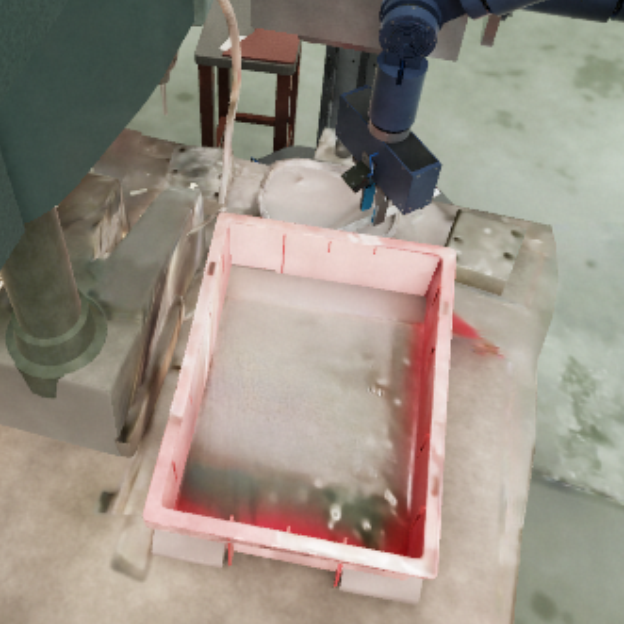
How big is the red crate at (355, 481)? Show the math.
Actual size ≈ 40.2 cm
Edge pixels: (287, 561), (342, 232)
Apparent size = √((342 − 287)² + (561 − 232)²) = 334 px
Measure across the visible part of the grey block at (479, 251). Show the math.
Actual size ≈ 9.4 cm
Edge pixels: (446, 240), (514, 263)
Apparent size = √((514 − 446)² + (263 − 240)²) = 72 px
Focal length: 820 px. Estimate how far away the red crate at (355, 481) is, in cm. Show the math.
Depth = focal length × actual size / apparent size = 820 × 40.2 / 334 = 98.7 cm
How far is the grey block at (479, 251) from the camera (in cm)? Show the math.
Depth = focal length × actual size / apparent size = 820 × 9.4 / 72 = 107.1 cm
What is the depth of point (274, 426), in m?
0.98
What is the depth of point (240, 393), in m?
1.01
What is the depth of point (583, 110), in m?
2.62
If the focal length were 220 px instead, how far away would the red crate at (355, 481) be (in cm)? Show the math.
Depth = focal length × actual size / apparent size = 220 × 40.2 / 334 = 26.5 cm
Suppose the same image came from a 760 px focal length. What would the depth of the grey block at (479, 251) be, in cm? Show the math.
Depth = focal length × actual size / apparent size = 760 × 9.4 / 72 = 99.2 cm
